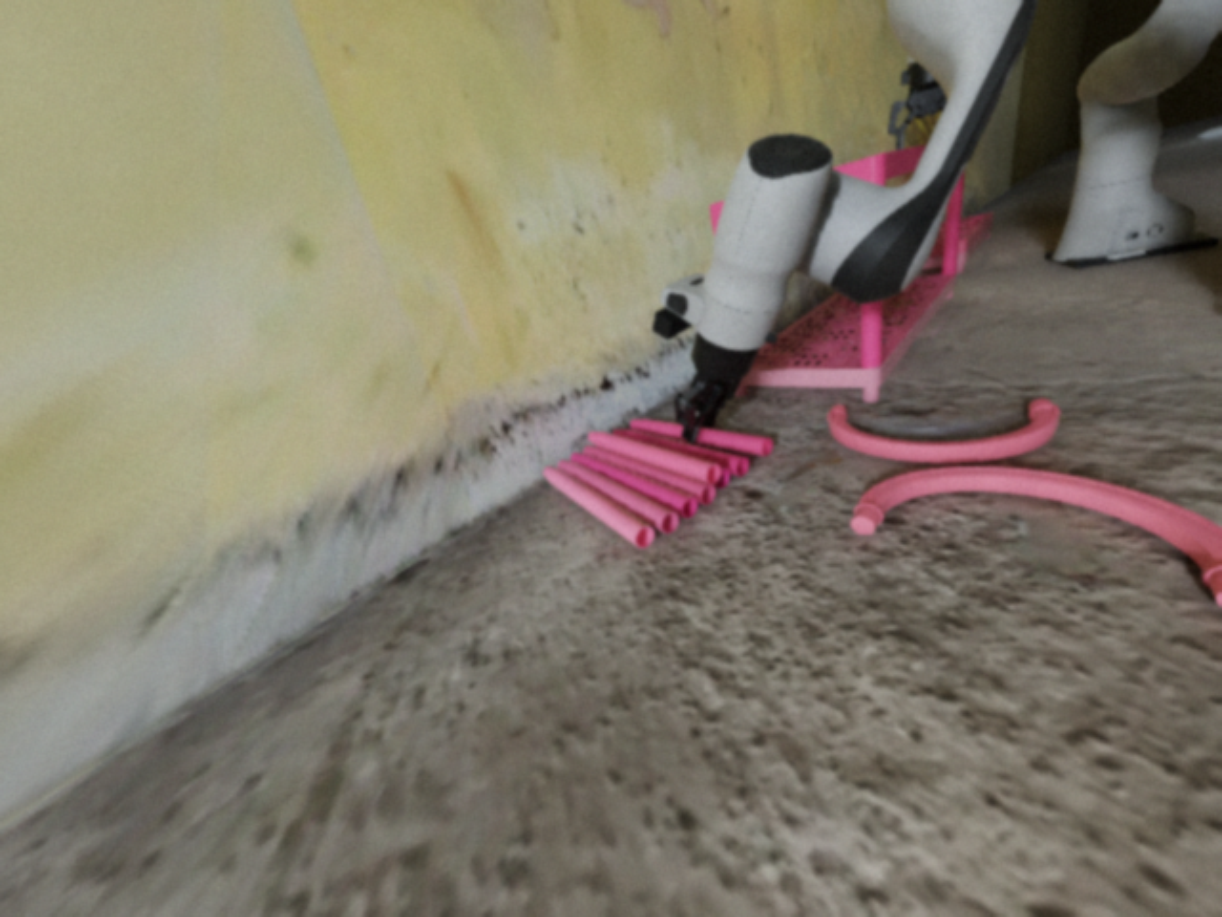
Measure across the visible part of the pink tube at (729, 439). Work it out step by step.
True size: about 10.0 cm
Opposite edges: (699, 435), (772, 447)
Size in pixels = sqrt((772 - 699)^2 + (447 - 435)^2) = 74 px
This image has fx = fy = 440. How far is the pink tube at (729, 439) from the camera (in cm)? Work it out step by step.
Depth = focal length * true size / size in pixels = 440 * 10.0 / 74 = 59.5 cm
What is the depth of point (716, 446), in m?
0.606
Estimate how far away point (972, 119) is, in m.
0.377
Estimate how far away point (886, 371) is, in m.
0.624
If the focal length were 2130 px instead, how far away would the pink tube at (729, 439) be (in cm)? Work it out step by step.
Depth = focal length * true size / size in pixels = 2130 * 10.0 / 74 = 287.8 cm
